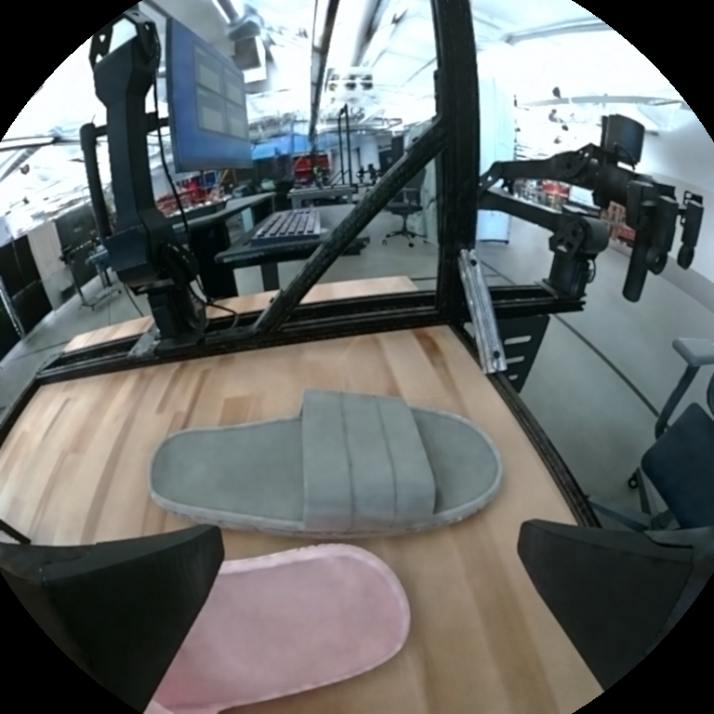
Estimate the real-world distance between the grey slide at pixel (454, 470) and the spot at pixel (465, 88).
Roughly 352 mm.

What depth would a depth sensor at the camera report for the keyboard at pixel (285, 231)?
Roughly 599 mm.

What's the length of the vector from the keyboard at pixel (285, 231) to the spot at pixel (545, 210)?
Roughly 533 mm.

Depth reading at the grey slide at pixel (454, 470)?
Roughly 175 mm.

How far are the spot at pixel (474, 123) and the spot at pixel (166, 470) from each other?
Roughly 424 mm.

